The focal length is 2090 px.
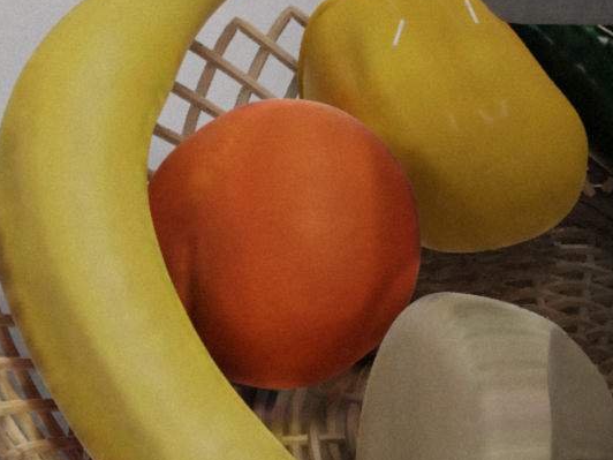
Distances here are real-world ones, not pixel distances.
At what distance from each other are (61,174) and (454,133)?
0.107 metres

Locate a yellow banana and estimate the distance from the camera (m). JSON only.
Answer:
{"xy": [97, 119], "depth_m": 0.523}

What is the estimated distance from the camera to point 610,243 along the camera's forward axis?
606 mm

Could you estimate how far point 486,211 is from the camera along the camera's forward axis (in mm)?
560

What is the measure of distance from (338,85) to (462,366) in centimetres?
13.3

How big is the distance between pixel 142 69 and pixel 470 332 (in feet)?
0.407

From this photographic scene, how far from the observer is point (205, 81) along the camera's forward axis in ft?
1.946

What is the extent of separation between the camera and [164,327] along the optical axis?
1.639ft

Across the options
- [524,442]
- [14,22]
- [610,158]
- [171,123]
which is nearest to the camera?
[524,442]

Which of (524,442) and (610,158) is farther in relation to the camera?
(610,158)

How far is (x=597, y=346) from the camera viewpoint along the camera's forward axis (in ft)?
1.877

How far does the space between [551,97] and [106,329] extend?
144 mm

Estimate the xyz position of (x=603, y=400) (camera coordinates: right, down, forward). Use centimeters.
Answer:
(7.0, 4.0, 49.8)

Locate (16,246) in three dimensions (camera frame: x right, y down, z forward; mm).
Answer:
(-70, 4, 507)

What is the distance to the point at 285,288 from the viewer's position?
1.687ft

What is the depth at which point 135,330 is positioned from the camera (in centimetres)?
49.6

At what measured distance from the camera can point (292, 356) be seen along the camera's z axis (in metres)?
0.524

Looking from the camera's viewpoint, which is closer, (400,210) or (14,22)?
(400,210)
